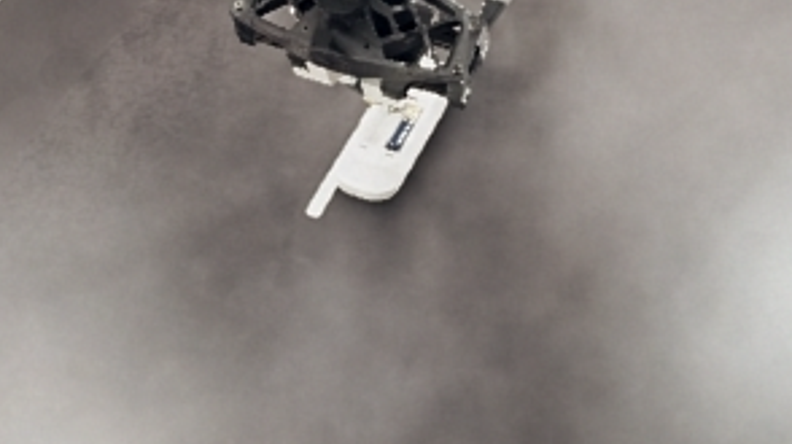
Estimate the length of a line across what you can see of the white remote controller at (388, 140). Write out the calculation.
Real size ≈ 4.6 cm
Opposite edges: (361, 125), (414, 156)
Size in the image = √((414 - 361)² + (156 - 125)²) = 61 px
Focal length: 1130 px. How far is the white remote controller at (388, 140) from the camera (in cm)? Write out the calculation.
Depth = focal length × real size / size in the image = 1130 × 4.6 / 61 = 85.2 cm
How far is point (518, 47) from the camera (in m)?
0.898
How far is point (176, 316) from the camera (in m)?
0.733
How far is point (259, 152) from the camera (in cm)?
82.3
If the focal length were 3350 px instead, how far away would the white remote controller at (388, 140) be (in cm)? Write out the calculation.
Depth = focal length × real size / size in the image = 3350 × 4.6 / 61 = 252.6 cm
